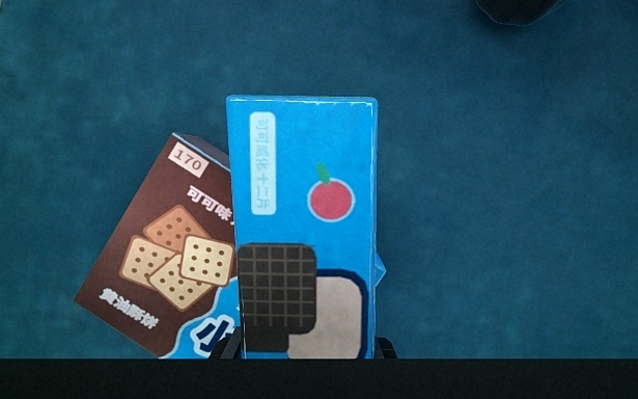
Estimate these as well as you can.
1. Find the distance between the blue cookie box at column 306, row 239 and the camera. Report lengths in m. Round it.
0.13m
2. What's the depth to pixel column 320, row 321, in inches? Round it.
5in
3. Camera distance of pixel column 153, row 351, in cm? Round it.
25cm
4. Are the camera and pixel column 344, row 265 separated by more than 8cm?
Yes
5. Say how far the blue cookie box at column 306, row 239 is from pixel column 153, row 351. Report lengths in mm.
183mm
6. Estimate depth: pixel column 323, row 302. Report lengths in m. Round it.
0.13m
